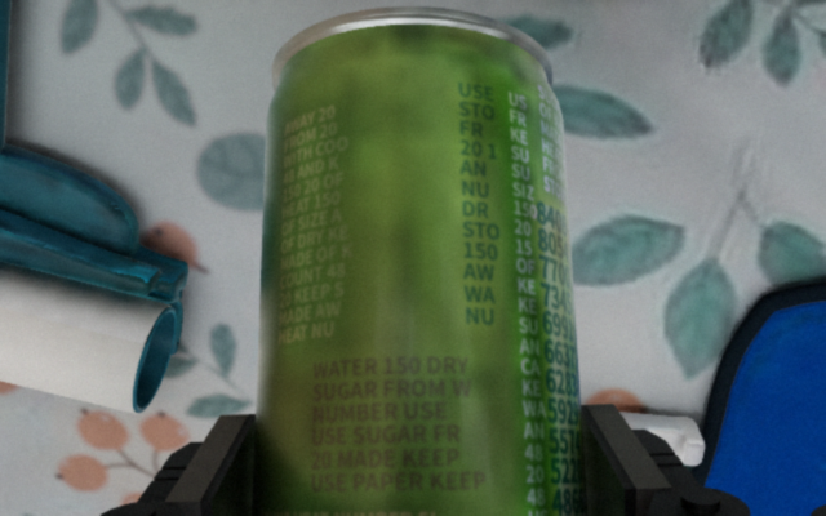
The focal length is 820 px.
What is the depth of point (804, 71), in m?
0.278
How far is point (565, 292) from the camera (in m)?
0.138
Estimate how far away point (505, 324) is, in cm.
12.5
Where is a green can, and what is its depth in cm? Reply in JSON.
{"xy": [405, 410], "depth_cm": 11.8}
